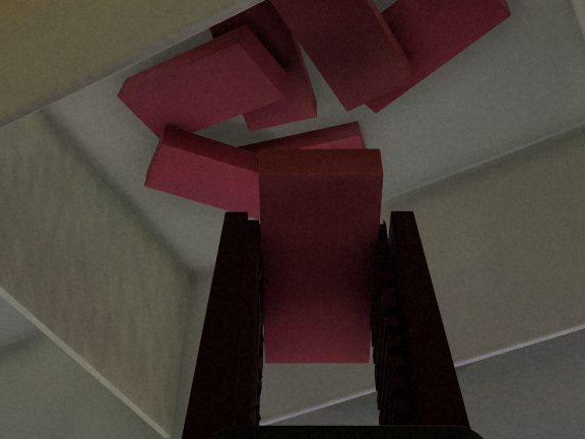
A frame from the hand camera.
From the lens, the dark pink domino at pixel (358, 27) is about 0.217 m away.
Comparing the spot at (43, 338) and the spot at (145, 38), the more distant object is the spot at (43, 338).
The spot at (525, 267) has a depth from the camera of 0.234 m.
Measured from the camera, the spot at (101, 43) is 0.172 m away.
